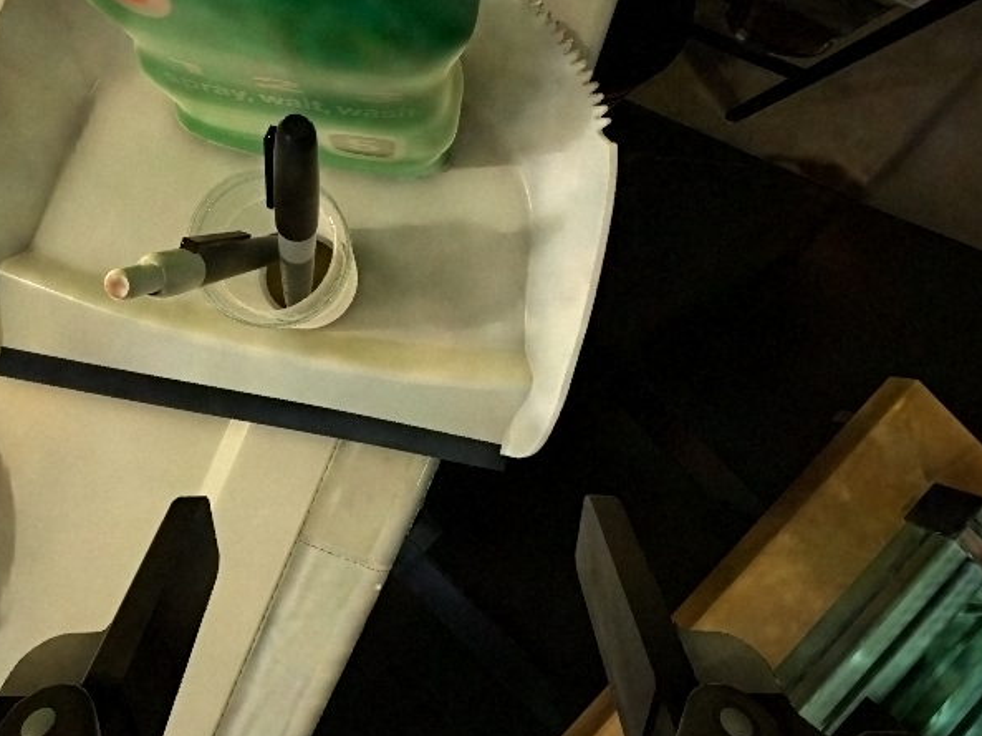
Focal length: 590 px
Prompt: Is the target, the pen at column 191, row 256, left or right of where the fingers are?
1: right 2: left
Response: 2

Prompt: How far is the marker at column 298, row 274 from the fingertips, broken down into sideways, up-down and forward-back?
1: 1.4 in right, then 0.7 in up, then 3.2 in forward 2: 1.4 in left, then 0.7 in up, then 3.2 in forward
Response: 2

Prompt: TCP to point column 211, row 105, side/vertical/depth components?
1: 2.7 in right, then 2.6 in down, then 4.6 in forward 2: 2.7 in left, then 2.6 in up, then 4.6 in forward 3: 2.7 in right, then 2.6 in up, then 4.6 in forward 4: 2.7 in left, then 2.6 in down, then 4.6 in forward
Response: 2

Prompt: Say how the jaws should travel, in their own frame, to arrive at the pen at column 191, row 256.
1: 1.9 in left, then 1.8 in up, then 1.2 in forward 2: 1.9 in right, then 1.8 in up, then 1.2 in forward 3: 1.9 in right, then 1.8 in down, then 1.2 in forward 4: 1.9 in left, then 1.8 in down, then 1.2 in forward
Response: 1

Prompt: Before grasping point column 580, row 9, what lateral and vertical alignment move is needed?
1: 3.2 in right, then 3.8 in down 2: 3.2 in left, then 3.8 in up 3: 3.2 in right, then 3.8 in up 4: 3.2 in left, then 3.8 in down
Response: 3

